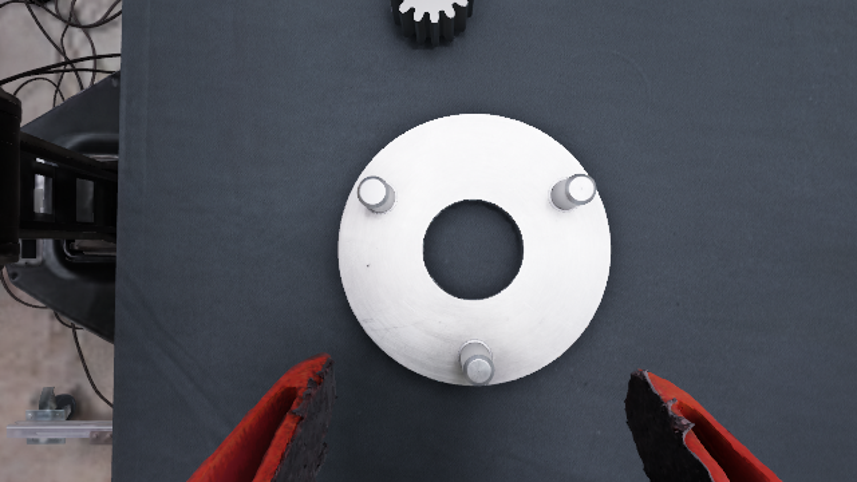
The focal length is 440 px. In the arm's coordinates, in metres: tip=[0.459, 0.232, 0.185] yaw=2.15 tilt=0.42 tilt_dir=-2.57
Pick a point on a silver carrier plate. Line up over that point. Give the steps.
Silver carrier plate: pixel (380, 224)
Spot straight below the gripper: (458, 306)
Offset right in the image ≈ -0.040 m
Offset up in the image ≈ 0.039 m
Image right, in the arm's axes = (cos(yaw), sin(yaw)) = (cos(2.15), sin(2.15)) = (-0.547, 0.837)
Image up, in the arm's axes = (-sin(yaw), cos(yaw)) = (-0.837, -0.547)
Move = offset right × image right + offset up × image up = -0.040 × (-0.547, 0.837) + 0.039 × (-0.837, -0.547) = (-0.011, -0.055) m
New position = tip + move = (0.459, 0.232) + (-0.011, -0.055) = (0.448, 0.177) m
Length of the move = √((-0.011)² + (-0.055)²) = 0.056 m
Lined up before the move (within 0.02 m)? 0.056 ≥ 0.02, so no
